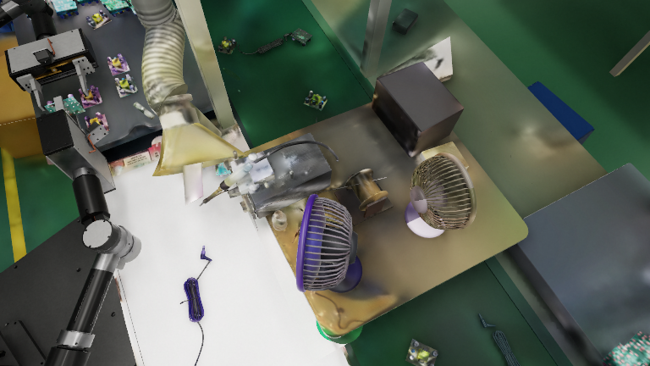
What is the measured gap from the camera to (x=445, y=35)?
1134 millimetres

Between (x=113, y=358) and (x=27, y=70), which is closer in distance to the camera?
(x=27, y=70)

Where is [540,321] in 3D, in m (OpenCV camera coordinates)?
(0.433, 0.278, 0.751)

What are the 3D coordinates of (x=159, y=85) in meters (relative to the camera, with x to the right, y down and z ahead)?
(-0.291, -0.171, 0.659)

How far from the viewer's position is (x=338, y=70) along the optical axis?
1.051 m

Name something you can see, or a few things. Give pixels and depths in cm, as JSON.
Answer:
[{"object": "spool", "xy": [366, 196], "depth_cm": 70.3}, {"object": "soldering station", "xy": [277, 178], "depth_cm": 70.8}, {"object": "dark box", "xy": [399, 102], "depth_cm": 77.0}, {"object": "beige fume duct", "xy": [163, 79], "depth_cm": 66.3}, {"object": "purple fan", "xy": [330, 244], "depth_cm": 55.5}, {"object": "cable hank", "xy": [506, 348], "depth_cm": 71.7}]

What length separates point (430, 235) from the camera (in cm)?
73.3

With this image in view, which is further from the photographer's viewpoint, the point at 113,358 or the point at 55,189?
the point at 55,189

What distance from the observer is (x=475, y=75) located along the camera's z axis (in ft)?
3.480

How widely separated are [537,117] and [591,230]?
34.3 cm

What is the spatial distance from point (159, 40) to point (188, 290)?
1.561 feet

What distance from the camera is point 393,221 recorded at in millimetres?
752

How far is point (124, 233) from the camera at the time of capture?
63.3 centimetres

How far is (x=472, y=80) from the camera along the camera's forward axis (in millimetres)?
1051

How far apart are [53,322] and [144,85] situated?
82.9cm

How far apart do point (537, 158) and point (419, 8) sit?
0.598 metres

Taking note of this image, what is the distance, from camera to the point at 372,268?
0.706 metres

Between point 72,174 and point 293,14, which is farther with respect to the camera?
point 293,14
